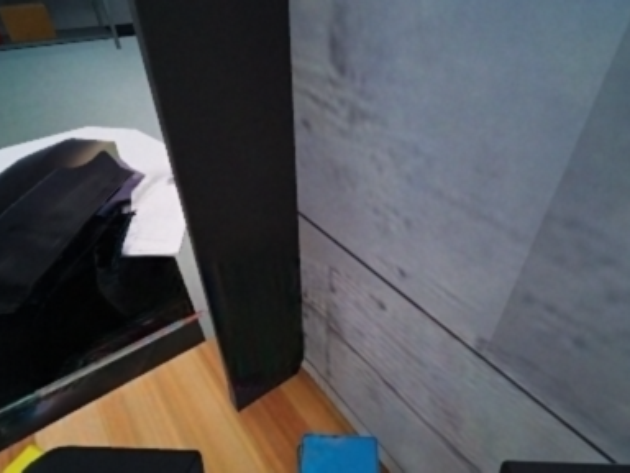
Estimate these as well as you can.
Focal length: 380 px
**Which has the larger distance to the camera, the surface at (319, 334) or the surface at (376, 339)?**
surface at (319, 334)

**If you stretched a string from the surface at (486, 391) straight to the surface at (420, 15), how long would it be in cm? Roughly is fine. Number only.**
10

**What distance separates the surface at (394, 311) from the surface at (602, 332) in cm? Roughly is fine. Number only.**
7

**The surface at (548, 390) is how far from the camera in cm? Roughly is fine. Number only.**
9

**How far is the surface at (420, 15) from where the picture was taken in cm? Roughly is fine. Number only.**
8

**Farther one, the surface at (394, 311) or the surface at (486, 391)?**
surface at (394, 311)

